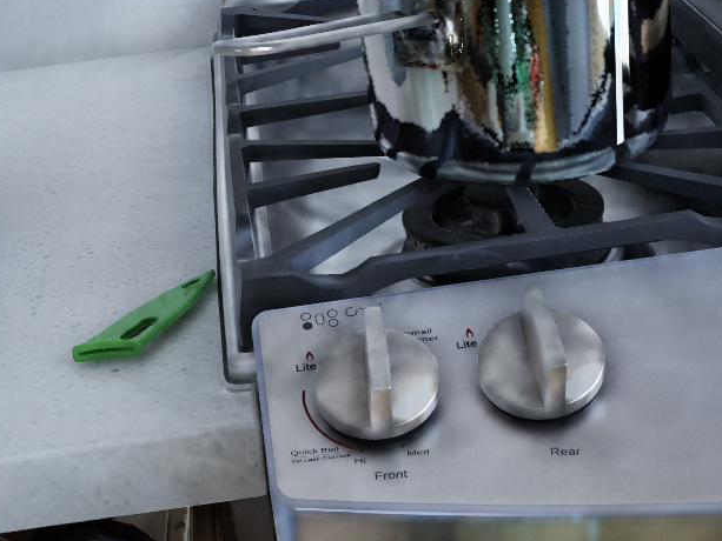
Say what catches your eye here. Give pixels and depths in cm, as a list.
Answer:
- green knife sheath (163,307): 77.1 cm
- range knob (365,396): 63.1 cm
- stainless steel pot (562,49): 72.2 cm

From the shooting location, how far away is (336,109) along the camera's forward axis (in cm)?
92.6

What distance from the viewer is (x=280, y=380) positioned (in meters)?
0.65

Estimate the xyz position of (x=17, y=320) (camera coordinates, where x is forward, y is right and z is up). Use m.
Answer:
(0.790, -0.178, -0.026)

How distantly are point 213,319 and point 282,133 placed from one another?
31.7 centimetres

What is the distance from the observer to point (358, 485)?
0.62m

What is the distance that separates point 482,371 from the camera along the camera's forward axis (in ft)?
2.10

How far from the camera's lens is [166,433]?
0.67m

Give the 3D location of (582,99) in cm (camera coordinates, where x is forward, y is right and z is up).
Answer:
(73.5, 10.6, 8.2)

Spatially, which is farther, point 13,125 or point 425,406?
point 13,125

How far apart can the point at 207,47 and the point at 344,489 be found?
2.232 ft

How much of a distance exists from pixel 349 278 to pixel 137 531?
21.2 cm

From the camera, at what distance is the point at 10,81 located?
120.0cm

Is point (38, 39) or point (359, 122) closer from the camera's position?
point (359, 122)

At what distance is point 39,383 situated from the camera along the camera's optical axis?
72.2 centimetres

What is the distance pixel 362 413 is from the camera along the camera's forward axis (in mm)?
626

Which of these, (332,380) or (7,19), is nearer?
(332,380)

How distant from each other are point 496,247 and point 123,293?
0.22 metres
